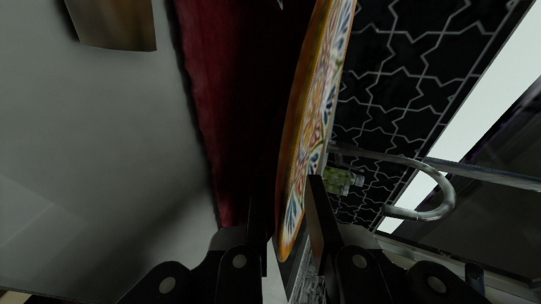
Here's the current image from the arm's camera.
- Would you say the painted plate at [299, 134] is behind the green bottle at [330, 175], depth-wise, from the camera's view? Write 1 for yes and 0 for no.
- 0
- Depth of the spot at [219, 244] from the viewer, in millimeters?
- It's roughly 66 mm from the lens.
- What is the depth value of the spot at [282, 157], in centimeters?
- Estimated at 9.0 cm.
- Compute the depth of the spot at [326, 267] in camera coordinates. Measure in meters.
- Approximately 0.068 m.
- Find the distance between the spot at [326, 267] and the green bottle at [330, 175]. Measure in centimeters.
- It's about 83.3 cm.
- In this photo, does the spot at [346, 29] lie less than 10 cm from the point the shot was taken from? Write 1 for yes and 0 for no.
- 0
